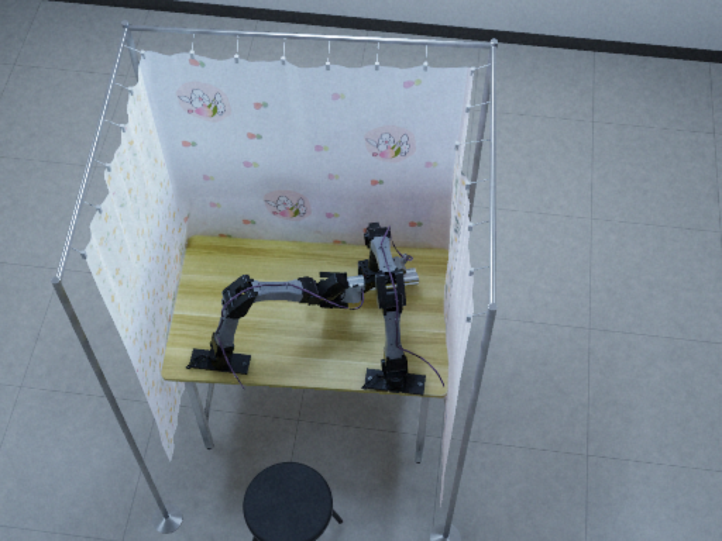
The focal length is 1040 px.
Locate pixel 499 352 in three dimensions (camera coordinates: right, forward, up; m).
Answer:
(0.603, 4.538, -0.358)

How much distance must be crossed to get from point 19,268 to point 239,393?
1224 mm

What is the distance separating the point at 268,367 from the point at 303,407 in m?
0.77

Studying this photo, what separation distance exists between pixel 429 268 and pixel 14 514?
1920 mm

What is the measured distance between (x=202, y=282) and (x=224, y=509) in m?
0.96

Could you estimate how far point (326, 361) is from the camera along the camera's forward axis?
3686 mm

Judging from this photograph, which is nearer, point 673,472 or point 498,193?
point 673,472

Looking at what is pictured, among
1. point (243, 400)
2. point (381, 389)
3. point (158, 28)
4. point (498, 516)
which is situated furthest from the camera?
point (243, 400)

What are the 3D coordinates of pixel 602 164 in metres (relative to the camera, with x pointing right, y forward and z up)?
(1.180, 5.095, 0.519)

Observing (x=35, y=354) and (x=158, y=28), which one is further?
(x=35, y=354)

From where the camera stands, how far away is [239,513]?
4153 millimetres

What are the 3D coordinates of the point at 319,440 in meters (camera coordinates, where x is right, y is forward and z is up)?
(-0.172, 4.320, -0.703)

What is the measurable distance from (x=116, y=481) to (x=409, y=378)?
1387mm

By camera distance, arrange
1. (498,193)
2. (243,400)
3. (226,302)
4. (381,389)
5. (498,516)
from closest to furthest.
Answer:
(226,302) → (381,389) → (498,516) → (243,400) → (498,193)

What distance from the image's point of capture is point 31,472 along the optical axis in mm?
4247

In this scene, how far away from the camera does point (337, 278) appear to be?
3.46m

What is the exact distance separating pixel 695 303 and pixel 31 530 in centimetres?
298.1

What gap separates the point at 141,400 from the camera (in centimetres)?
441.8

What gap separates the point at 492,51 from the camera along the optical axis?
3.07 meters

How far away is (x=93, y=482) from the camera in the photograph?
422.3 cm

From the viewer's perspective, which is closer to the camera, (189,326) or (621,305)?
(189,326)

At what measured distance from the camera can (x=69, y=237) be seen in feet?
8.91

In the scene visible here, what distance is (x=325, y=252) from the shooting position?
12.902ft
